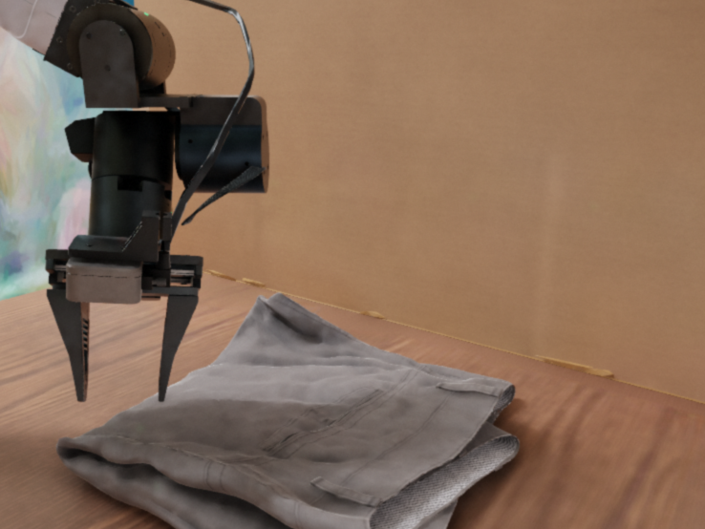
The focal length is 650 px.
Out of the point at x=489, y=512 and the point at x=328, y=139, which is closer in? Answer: point at x=489, y=512
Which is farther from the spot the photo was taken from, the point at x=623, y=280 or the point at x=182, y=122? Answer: point at x=623, y=280
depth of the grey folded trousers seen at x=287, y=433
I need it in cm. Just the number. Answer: 47.8
